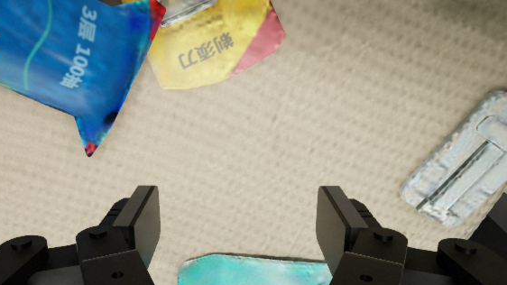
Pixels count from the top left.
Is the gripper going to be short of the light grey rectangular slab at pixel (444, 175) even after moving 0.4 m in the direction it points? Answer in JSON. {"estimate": false}
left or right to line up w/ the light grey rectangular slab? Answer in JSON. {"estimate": "right"}
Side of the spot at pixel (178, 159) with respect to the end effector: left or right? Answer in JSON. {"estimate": "left"}
